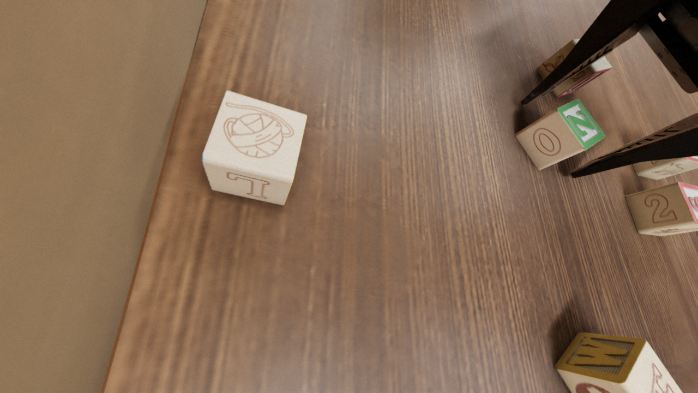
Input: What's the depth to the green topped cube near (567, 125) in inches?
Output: 6.4 inches
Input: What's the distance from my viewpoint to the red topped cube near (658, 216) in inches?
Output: 7.5 inches
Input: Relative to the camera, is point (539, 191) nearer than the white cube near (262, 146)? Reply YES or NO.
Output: NO
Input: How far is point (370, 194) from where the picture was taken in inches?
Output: 5.4 inches
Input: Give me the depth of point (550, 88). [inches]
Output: 7.1 inches
